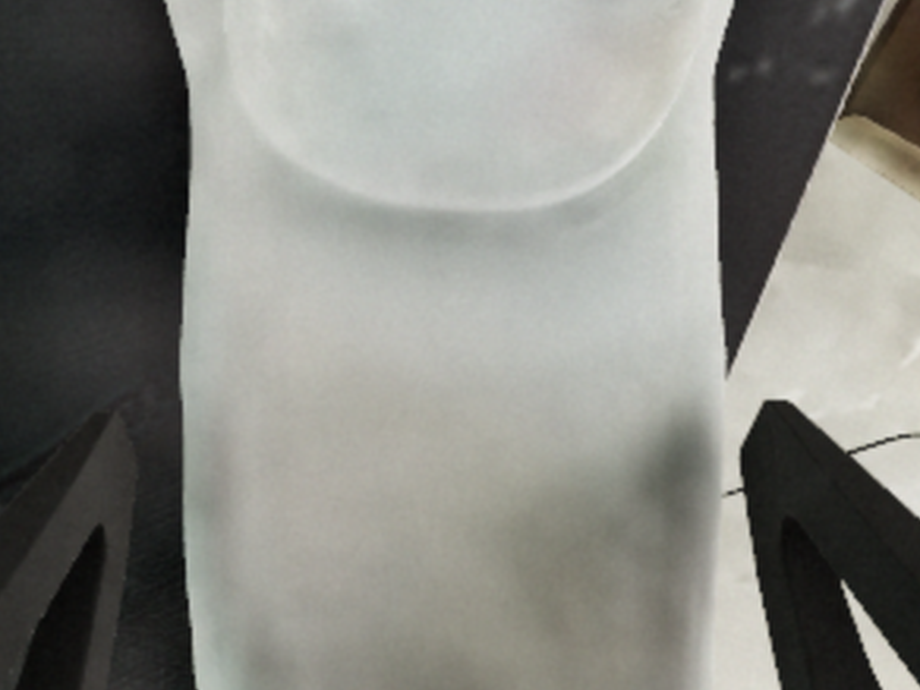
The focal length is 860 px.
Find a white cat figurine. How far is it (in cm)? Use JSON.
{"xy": [546, 307], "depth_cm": 12.3}
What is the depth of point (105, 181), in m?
0.160
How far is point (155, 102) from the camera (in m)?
0.153
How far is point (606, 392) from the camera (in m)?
0.122
